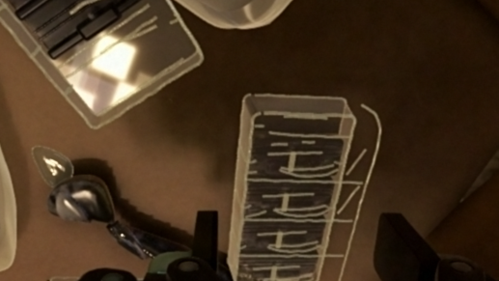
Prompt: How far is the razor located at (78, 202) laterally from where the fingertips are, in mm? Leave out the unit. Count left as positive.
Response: 79

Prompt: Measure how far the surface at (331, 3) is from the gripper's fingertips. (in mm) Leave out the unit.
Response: 81

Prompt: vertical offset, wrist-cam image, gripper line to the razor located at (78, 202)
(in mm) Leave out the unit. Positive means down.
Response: -9

